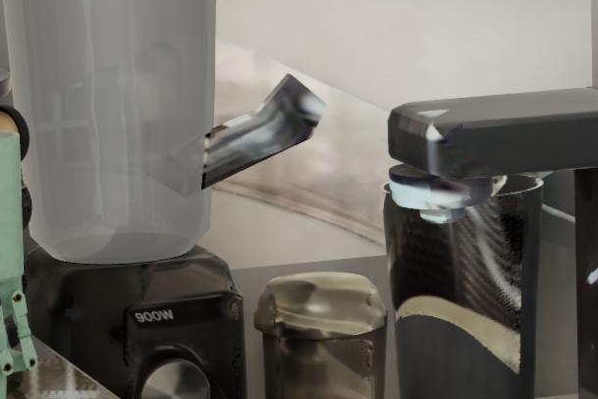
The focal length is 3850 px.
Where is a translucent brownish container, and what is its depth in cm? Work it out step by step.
Pixel: (328, 326)
Edges: (264, 380), (384, 380)
Apparent span = 384 - 264 = 120 px
Actual span ≈ 9.7 cm
Depth = focal length * actual span / apparent span = 3850 * 9.7 / 120 = 311.2 cm
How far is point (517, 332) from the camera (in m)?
3.22
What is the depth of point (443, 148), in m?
2.90
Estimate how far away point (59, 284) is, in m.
3.02
